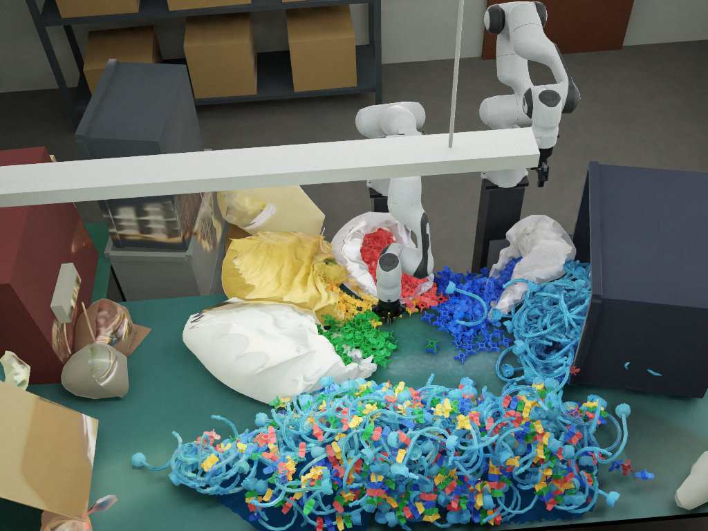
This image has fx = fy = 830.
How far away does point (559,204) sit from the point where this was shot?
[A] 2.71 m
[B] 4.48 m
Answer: [B]
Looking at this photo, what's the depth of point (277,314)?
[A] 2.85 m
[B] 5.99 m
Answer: [A]
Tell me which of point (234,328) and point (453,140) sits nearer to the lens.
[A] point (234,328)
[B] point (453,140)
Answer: [B]
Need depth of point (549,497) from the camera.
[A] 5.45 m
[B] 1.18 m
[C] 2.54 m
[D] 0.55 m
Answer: [C]
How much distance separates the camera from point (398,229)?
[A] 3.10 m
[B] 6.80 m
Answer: [A]
